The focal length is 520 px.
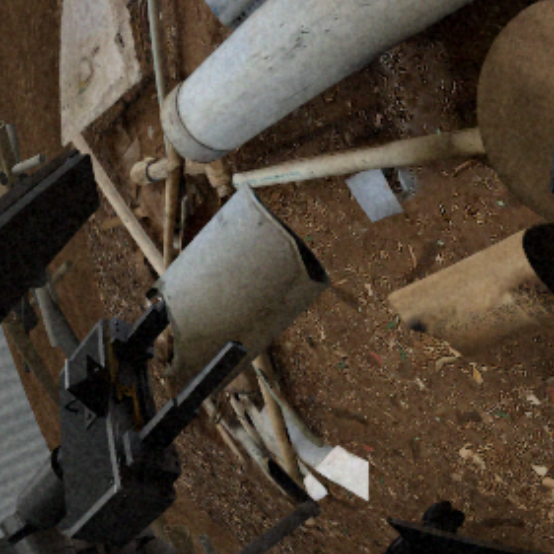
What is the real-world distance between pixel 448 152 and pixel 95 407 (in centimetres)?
37.4

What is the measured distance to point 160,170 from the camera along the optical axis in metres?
0.812

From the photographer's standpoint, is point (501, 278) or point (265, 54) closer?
point (501, 278)

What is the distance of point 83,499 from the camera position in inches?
12.63

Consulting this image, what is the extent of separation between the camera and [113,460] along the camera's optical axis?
312 mm

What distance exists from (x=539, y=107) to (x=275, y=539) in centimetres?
54.8

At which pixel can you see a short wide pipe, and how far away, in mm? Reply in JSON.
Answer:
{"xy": [207, 306], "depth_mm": 296}

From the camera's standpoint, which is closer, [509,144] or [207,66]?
[509,144]

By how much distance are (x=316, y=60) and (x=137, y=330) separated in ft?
0.934

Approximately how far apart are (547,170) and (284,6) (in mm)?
275

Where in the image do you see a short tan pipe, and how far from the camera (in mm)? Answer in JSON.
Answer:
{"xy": [515, 288], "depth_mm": 387}

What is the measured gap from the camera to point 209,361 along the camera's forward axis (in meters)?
0.306

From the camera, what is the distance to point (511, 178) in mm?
374

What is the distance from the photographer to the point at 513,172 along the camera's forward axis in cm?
37.0

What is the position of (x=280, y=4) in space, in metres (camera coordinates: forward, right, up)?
(0.438, -0.002, 0.250)

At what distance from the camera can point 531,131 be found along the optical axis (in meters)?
0.343

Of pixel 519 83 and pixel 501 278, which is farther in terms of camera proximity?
pixel 501 278

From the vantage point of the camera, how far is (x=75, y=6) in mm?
1010

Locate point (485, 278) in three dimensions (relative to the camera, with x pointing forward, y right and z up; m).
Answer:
(0.414, 0.174, -0.004)
